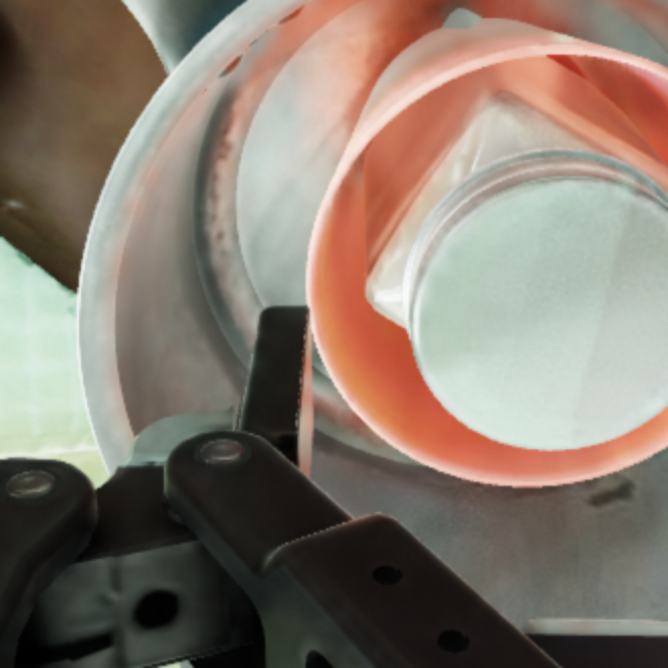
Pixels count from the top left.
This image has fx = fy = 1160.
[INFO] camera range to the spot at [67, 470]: 11.6 cm
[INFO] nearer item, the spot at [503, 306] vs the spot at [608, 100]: the spot at [503, 306]
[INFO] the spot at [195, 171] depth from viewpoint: 26.0 cm
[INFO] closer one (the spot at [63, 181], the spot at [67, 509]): the spot at [67, 509]
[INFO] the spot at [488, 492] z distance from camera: 28.5 cm
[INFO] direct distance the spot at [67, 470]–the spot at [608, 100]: 16.3 cm
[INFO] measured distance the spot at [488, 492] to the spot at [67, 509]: 18.6 cm
